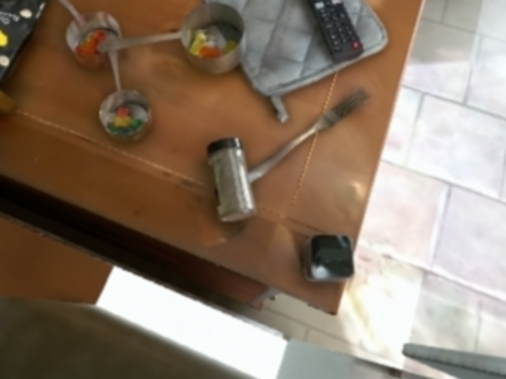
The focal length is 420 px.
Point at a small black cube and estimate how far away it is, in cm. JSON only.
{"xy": [332, 248], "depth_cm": 43.6}
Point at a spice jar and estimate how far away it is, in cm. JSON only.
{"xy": [232, 173], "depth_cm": 48.0}
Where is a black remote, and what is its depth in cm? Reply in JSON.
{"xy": [332, 15], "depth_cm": 57.1}
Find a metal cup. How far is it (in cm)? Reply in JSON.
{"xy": [104, 21], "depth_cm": 59.6}
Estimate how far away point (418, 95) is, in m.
1.533
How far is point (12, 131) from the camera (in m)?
0.555
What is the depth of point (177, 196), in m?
0.517
